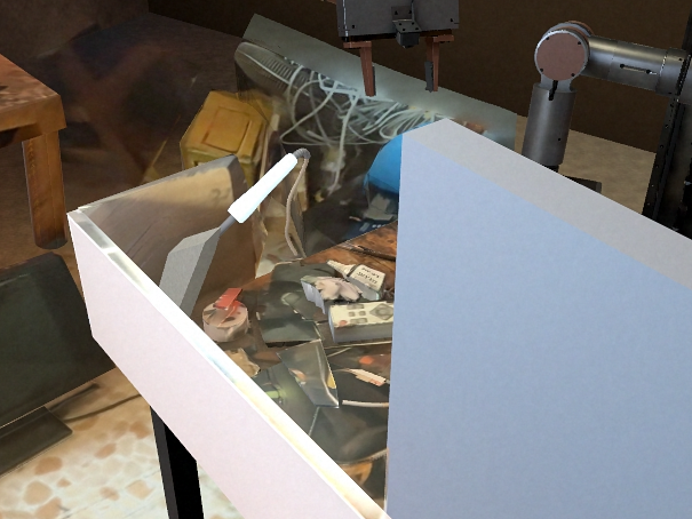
* **estimated depth of the glue container near column 363, row 276 (inches):** 41.6
* **nearer to lens (the white tapered cylinder near column 238, row 212 / the surface at column 445, row 134):** surface at column 445, row 134
* **the grey angular slab near column 188, row 257 camera distance (inches):** 36.8
* **the glossy grey plate near column 309, row 357 camera range (inches):** 36.5
* **depth reading for the surface at column 307, row 328 (inches):** 39.3
* **depth at the remote control near column 381, row 316 (inches):** 38.9
* **measured distance the white tapered cylinder near column 238, row 212 to the glossy grey plate near column 309, row 357 (inches):** 6.9
* **viewer distance to the surface at column 289, row 372 (inches):** 35.3
